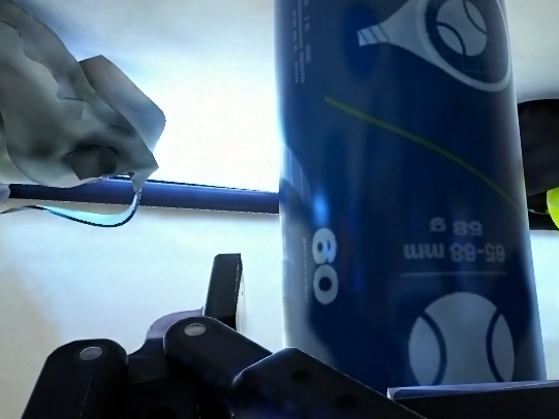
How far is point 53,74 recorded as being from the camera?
9.86 inches

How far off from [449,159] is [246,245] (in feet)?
0.996

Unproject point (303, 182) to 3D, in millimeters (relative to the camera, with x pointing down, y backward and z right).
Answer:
(-8, -162, 7)

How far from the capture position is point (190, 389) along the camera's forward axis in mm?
109

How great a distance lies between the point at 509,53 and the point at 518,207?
1.87 inches

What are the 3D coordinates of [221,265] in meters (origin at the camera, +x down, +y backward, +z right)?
(0.014, -0.145, -0.014)

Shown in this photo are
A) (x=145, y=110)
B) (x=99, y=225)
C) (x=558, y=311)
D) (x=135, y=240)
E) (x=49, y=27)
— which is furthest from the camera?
(x=558, y=311)

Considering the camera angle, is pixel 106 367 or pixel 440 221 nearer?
pixel 106 367

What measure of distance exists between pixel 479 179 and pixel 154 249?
0.295 meters

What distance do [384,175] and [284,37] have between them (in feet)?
0.188

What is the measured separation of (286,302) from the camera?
16.8 cm

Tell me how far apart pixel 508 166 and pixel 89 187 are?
296 millimetres

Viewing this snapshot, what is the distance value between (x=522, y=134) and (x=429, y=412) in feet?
0.976

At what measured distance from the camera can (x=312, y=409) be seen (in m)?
0.083

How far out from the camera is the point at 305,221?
160 millimetres

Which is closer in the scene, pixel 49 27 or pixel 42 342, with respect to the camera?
pixel 49 27

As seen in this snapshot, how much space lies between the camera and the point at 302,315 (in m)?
0.158

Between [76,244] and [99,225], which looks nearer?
[99,225]

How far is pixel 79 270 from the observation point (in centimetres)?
38.3

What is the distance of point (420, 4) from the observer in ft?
0.507

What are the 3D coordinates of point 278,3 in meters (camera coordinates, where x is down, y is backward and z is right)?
(-0.064, -0.183, 0.000)

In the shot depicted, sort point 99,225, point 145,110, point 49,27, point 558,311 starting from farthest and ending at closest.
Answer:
point 558,311 → point 99,225 → point 145,110 → point 49,27

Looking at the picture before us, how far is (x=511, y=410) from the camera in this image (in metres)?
0.091
